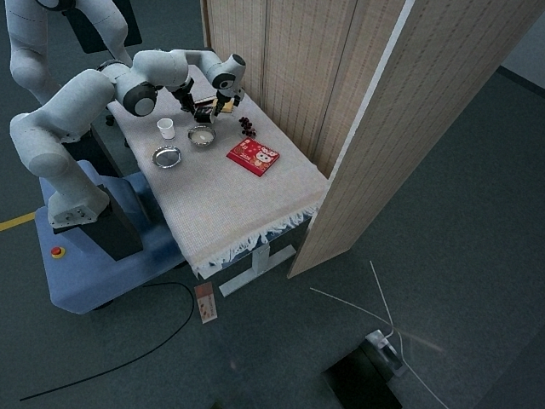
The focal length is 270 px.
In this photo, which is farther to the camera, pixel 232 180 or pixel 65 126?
pixel 232 180

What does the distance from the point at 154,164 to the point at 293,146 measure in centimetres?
68.5

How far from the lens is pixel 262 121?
1.487 m

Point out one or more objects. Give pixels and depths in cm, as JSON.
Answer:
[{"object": "bowl", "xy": [211, 134], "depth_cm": 136.6}, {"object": "white paper cup", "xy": [167, 126], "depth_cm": 135.3}]

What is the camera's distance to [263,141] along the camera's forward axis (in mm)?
1398

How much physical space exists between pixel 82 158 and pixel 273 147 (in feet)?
3.309

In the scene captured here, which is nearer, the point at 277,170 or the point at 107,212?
the point at 107,212

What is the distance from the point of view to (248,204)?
46.21 inches

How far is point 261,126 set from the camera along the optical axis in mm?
1463

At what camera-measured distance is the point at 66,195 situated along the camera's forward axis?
972 mm

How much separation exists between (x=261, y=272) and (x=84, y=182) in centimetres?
111.5

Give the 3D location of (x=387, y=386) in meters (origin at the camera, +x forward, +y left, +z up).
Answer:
(1.431, -0.611, -0.970)

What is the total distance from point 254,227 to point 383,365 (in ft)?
3.697

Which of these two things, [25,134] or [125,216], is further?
[125,216]

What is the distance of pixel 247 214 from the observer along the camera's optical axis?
3.763 feet

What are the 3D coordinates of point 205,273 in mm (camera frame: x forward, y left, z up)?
(993, 247, -254)

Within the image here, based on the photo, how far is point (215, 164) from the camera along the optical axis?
1291mm

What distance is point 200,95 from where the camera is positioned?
1.579 metres
